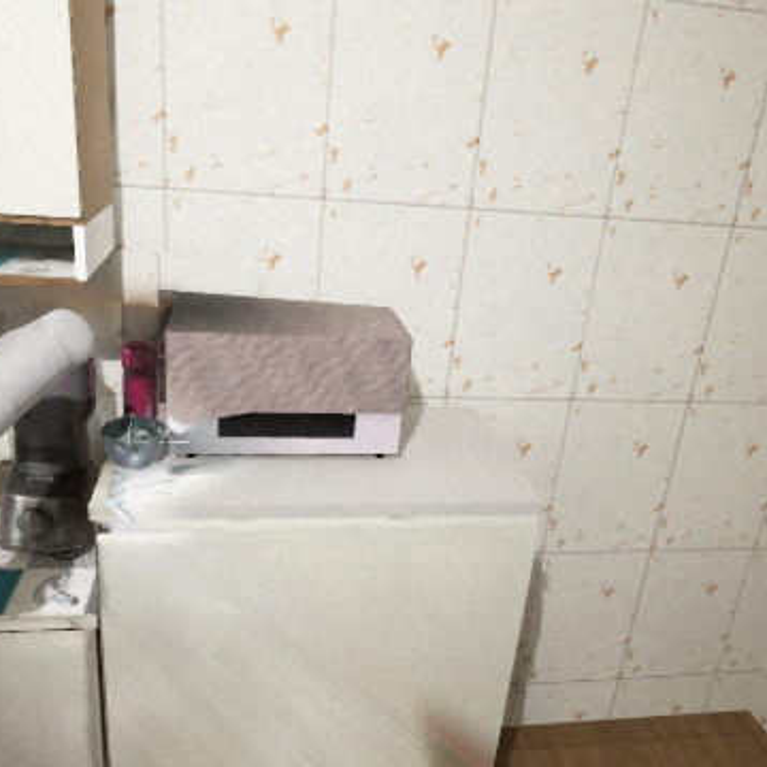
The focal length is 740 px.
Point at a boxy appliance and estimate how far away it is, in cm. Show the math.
Location: (329, 354)
Edges: (166, 373), (409, 373)
Apparent size = 409 − 166 = 243 px
Physical size ≈ 44.3 cm
Depth = focal length × physical size ÷ apparent size = 740 × 44.3 ÷ 243 = 134.9 cm
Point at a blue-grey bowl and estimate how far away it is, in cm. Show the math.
Location: (141, 457)
Edges: (106, 451), (163, 435)
Apparent size = √((163 − 106)² + (451 − 435)²) = 59 px
Physical size ≈ 10.3 cm
Depth = focal length × physical size ÷ apparent size = 740 × 10.3 ÷ 59 = 129.2 cm
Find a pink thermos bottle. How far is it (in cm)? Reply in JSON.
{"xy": [148, 365], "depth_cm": 149.4}
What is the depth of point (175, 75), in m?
1.44
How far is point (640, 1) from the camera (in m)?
1.53
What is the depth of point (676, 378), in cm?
187.1
